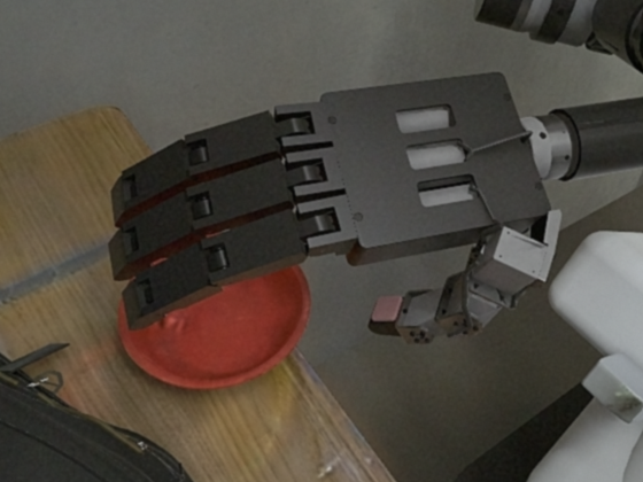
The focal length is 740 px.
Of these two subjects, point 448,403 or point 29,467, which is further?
point 448,403

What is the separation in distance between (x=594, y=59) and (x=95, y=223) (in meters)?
1.099

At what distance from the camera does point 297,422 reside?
0.626 metres

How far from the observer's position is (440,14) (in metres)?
1.128

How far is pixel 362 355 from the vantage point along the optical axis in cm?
168.1

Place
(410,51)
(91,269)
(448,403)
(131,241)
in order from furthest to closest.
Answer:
(448,403)
(410,51)
(91,269)
(131,241)

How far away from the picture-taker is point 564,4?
0.725 m

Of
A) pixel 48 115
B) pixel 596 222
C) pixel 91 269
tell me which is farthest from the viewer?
pixel 596 222

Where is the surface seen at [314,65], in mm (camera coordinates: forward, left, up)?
(1057, 11, 253)

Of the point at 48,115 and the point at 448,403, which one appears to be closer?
the point at 48,115

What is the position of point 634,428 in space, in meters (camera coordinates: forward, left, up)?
(0.716, -0.309, -0.185)

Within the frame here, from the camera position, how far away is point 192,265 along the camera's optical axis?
45.5 centimetres

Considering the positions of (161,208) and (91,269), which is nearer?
(161,208)

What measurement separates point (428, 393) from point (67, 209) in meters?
1.033

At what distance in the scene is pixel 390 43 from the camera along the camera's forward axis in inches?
43.74

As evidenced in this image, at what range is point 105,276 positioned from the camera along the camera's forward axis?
73.2 centimetres

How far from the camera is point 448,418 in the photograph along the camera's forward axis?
1.575m

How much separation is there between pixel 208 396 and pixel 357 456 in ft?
0.455

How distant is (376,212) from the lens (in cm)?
44.5

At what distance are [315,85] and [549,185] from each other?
33.21 inches

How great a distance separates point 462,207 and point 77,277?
430 mm

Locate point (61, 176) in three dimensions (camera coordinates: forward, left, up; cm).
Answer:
(82.4, 28.5, 7.2)
